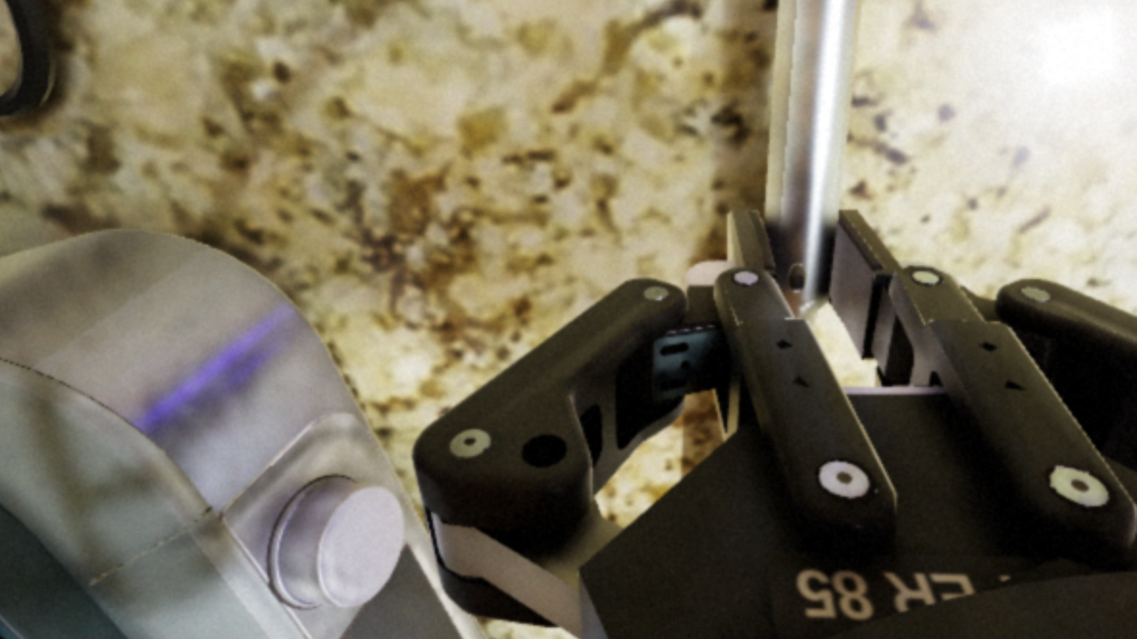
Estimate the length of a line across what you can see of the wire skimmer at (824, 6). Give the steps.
True size ≈ 1.7 cm
Opposite edges: (779, 2), (861, 11)
Size in pixels = √((861 - 779)² + (11 - 2)²) = 82 px
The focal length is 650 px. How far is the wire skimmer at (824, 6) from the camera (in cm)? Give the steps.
Depth = focal length × true size / size in pixels = 650 × 1.7 / 82 = 13.5 cm
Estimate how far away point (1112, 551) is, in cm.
6.7
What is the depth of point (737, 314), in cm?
11.3
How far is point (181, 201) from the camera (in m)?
0.191
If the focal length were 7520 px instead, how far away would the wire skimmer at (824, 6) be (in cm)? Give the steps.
Depth = focal length × true size / size in pixels = 7520 × 1.7 / 82 = 155.9 cm
